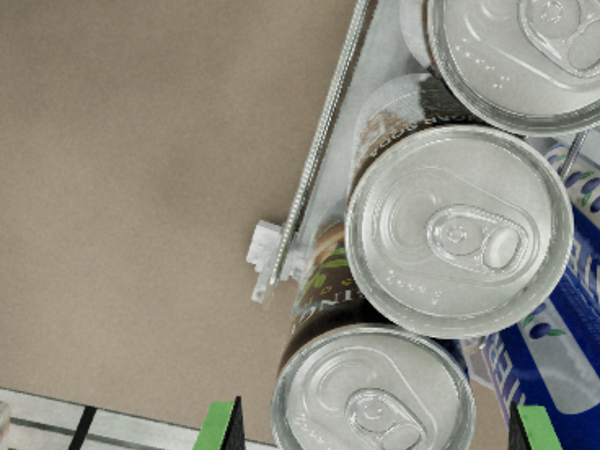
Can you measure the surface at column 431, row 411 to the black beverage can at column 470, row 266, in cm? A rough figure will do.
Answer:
4 centimeters
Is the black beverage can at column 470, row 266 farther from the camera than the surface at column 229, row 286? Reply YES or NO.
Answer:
NO
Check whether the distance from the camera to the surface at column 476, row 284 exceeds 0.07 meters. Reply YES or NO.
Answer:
YES
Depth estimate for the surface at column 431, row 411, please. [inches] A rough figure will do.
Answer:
6 inches
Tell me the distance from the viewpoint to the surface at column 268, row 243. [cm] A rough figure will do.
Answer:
27 centimeters
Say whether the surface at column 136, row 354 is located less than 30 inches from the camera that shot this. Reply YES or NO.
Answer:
YES
